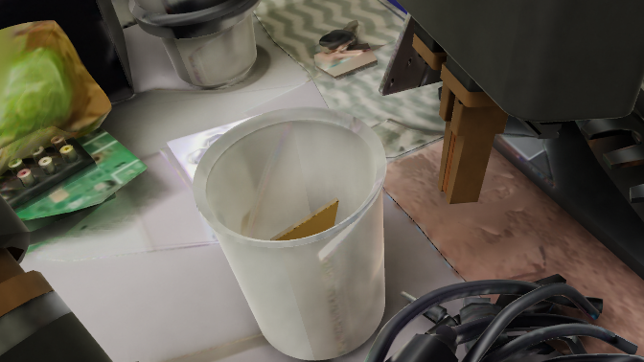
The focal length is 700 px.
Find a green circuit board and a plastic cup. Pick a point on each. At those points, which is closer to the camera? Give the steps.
Green circuit board: pixel (56, 174), depth ≈ 41.6 cm
Plastic cup: pixel (308, 287), depth ≈ 28.9 cm
Compare the depths: 28.9 < 41.6
Closer: plastic cup
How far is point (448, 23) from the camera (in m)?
0.253
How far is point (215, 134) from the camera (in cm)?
46.8
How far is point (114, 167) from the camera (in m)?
0.426
